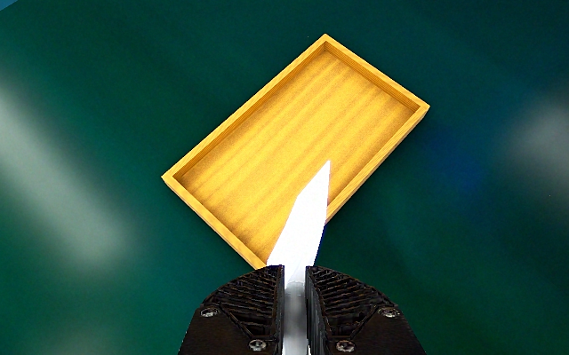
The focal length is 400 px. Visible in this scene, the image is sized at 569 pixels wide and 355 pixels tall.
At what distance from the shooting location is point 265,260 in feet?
1.324

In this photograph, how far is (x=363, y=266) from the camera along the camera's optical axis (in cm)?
40.9

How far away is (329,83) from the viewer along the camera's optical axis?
0.491m

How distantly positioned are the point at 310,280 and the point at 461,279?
0.315m

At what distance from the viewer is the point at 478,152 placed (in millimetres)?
463

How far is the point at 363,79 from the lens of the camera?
1.620 feet

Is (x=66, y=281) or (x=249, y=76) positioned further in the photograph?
(x=249, y=76)

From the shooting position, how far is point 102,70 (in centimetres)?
50.7

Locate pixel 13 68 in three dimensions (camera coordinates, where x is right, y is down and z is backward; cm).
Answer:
(-34.7, -14.0, -50.7)

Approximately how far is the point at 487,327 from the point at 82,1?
64.5cm

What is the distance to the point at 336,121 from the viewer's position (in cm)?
46.9

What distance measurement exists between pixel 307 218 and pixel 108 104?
369 mm

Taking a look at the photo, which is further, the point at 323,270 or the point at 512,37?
the point at 512,37

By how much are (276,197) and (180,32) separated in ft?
0.899

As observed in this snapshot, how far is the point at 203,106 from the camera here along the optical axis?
486mm

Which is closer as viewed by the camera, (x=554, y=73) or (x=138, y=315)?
(x=138, y=315)

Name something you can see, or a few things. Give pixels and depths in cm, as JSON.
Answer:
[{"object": "wooden tray", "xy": [204, 214], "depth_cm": 40.5}]

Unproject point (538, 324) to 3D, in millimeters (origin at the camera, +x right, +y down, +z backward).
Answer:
(249, 144, -388)
